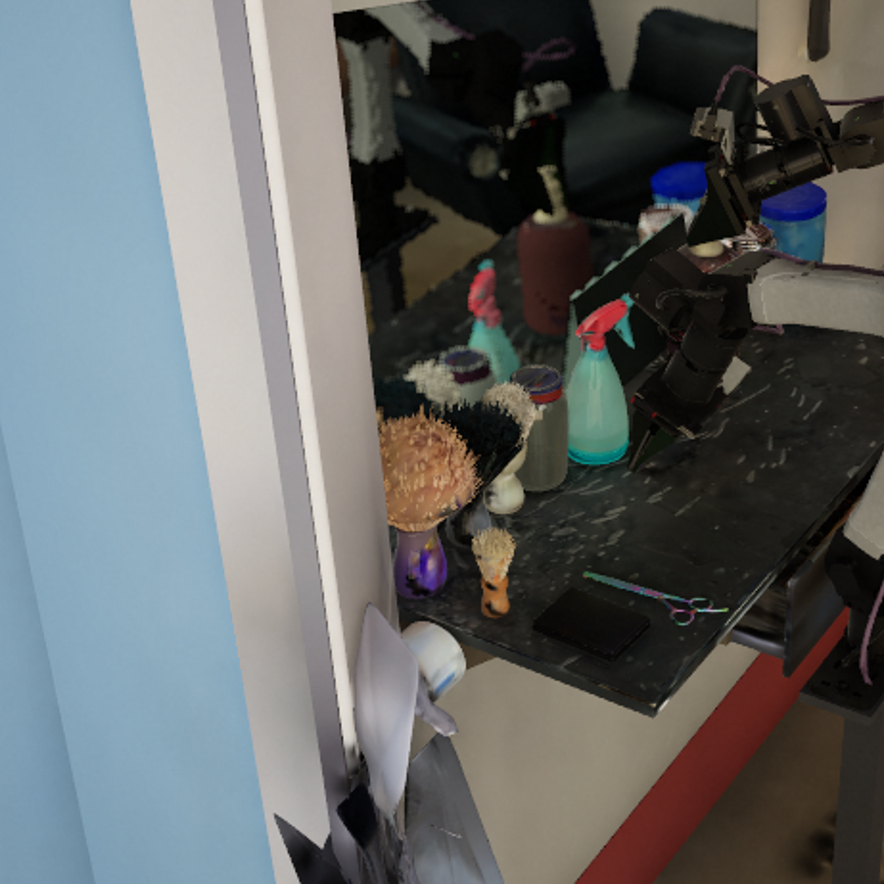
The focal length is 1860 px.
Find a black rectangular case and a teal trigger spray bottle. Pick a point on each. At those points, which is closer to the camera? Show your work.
Black rectangular case: pixel (616, 631), depth ≈ 204.4 cm
Teal trigger spray bottle: pixel (610, 426), depth ≈ 233.0 cm
Depths: 204.4 < 233.0
Answer: black rectangular case
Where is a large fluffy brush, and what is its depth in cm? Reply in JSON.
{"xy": [422, 445], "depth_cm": 203.1}
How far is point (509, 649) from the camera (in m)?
2.052
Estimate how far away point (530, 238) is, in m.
2.279
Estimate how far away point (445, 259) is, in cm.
213.1
